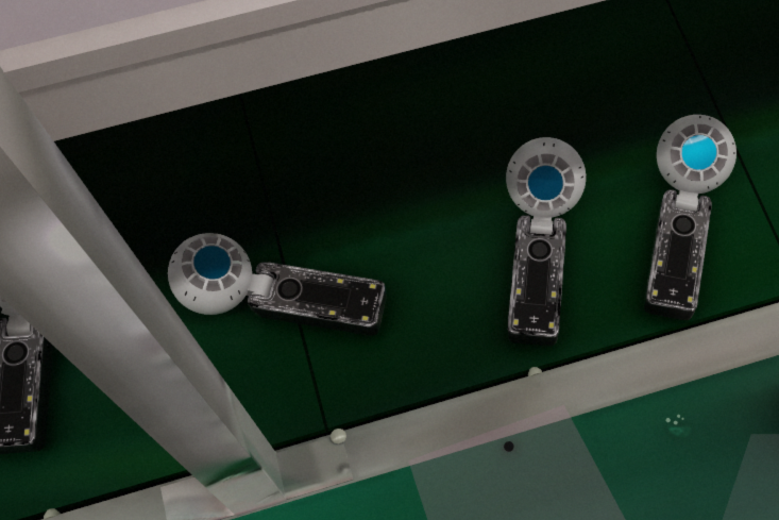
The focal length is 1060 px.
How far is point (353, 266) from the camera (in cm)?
89.5
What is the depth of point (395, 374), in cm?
85.8
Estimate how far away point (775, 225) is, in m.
0.91
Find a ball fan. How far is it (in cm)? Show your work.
Position in the image: (537, 274)
Edges: (545, 137), (545, 345)
Apparent size = 345 − 137 = 208 px
Actual size ≈ 16.7 cm
Distance = focal length × actual size / apparent size = 1060 × 16.7 / 208 = 85.1 cm
